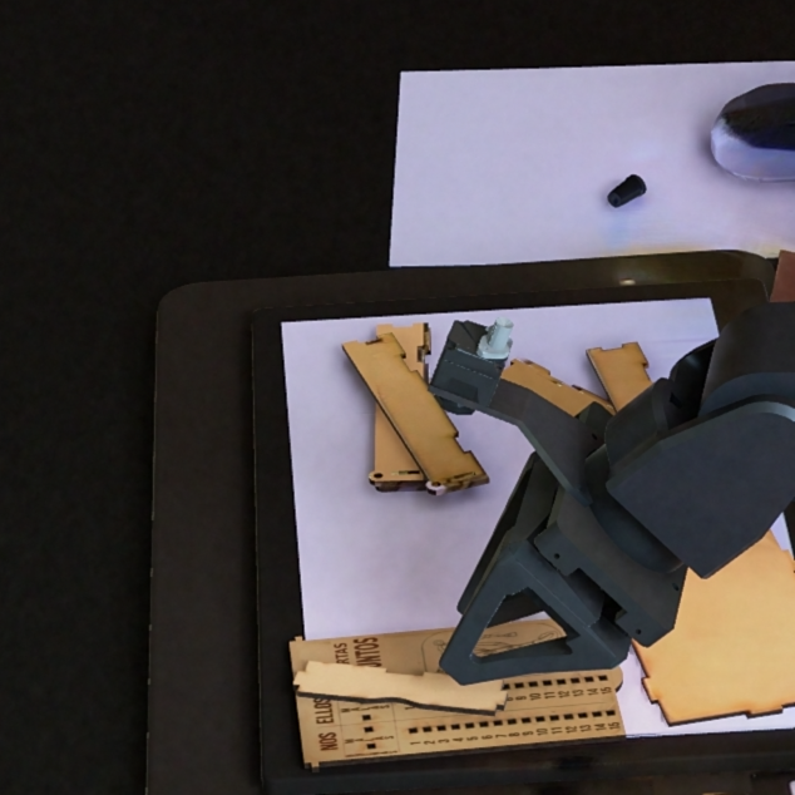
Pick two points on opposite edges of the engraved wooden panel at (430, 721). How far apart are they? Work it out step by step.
True span ≈ 13.2 cm
Opposite edges: (301, 731), (619, 708)
Apparent span = sqrt((619 - 301)^2 + (731 - 708)^2) = 319 px
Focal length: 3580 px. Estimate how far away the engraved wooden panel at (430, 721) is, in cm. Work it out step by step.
Distance from the camera = focal length * true span / apparent span = 3580 * 13.2 / 319 = 148.1 cm
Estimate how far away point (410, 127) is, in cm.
198.0
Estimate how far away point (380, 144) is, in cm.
197.0
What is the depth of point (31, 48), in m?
2.100
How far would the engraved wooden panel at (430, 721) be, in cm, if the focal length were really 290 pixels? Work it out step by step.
Distance from the camera = focal length * true span / apparent span = 290 * 13.2 / 319 = 12.0 cm
